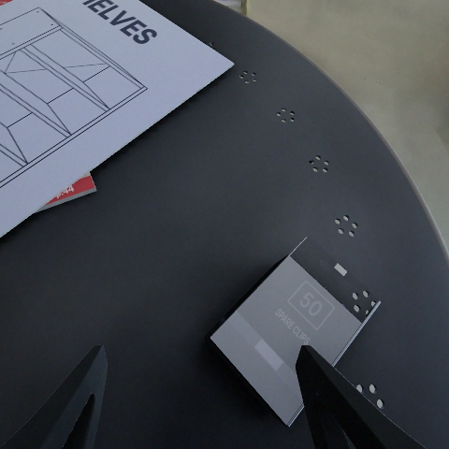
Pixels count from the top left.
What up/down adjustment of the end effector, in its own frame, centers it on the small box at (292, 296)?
1.3 cm down
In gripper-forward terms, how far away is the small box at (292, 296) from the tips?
4.5 cm
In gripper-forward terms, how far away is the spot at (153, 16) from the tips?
26.7 cm
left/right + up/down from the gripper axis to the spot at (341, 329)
7.8 cm right; 2.5 cm down
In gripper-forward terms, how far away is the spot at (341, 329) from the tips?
3.2 cm
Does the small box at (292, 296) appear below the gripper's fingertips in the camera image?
no
